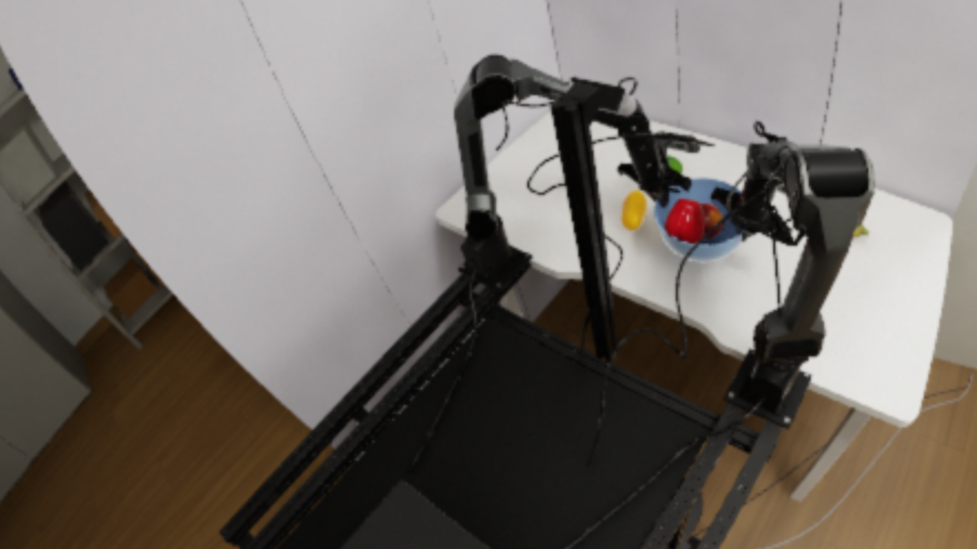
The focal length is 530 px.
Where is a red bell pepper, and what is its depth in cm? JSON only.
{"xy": [692, 220], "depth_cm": 97.9}
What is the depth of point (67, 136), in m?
0.579
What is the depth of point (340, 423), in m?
0.917
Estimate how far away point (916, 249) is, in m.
0.998
